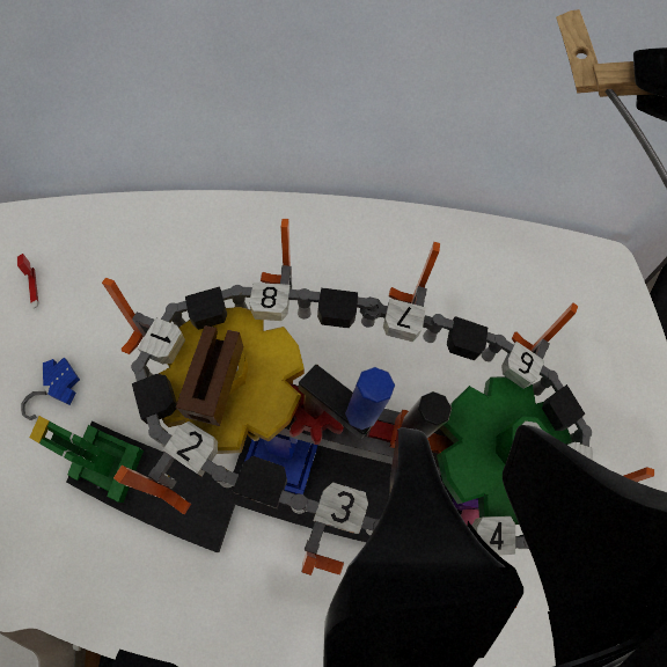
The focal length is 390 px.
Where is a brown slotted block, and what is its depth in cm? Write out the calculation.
Position in the image: (210, 361)
Edge pixels: (188, 367), (232, 381)
Span in the image = √((232 - 188)² + (381 - 367)²) = 46 px
Real span ≈ 2.3 cm
Depth = focal length × real span / span in the image = 390 × 2.3 / 46 = 19.5 cm
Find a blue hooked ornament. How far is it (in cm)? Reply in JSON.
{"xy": [59, 379], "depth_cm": 36.0}
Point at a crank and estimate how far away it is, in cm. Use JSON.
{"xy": [373, 390], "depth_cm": 14.4}
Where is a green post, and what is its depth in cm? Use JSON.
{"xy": [82, 453], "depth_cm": 26.7}
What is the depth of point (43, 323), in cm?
40.2
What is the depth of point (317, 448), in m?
0.34
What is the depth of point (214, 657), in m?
0.25
